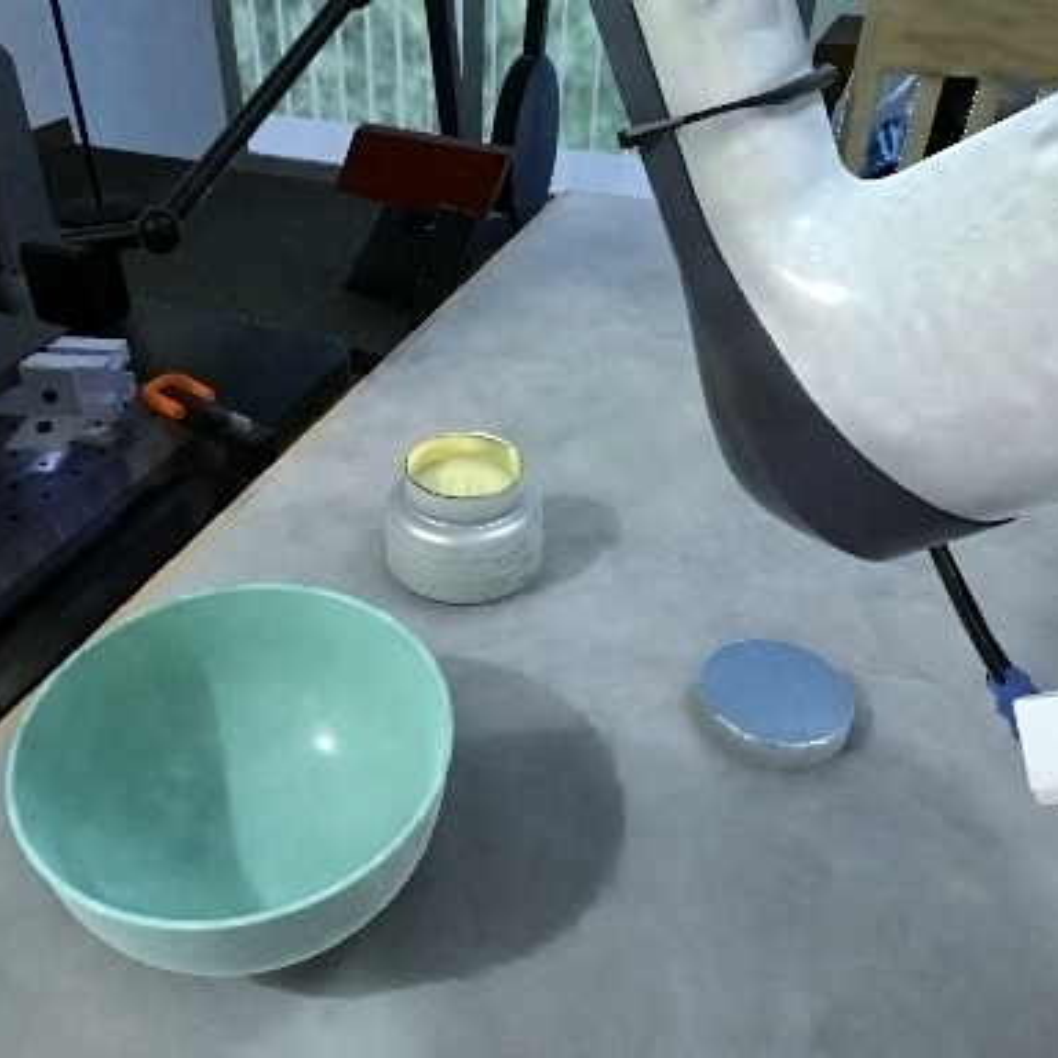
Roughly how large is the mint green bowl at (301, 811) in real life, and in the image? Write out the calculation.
Actual size ≈ 15.0 cm
Edges: (71, 910), (410, 631)
Apparent size = √((410 - 71)² + (910 - 631)²) = 439 px
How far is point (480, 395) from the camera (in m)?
0.657
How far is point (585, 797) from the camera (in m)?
0.396
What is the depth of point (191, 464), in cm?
64.4
